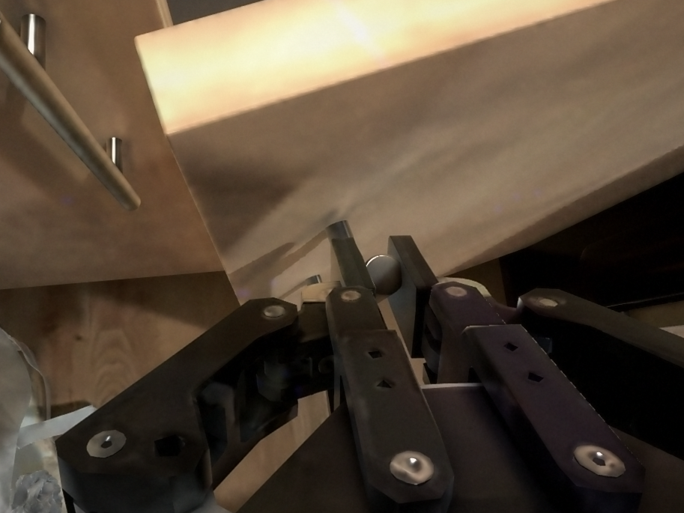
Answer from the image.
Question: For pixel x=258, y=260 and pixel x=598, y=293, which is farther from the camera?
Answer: pixel x=598, y=293

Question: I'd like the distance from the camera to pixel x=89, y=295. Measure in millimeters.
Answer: 780

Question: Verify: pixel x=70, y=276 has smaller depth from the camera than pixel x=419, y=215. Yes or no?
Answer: No.

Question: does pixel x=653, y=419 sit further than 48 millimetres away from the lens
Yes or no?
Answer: Yes.

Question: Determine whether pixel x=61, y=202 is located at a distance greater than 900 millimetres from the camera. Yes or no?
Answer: No.

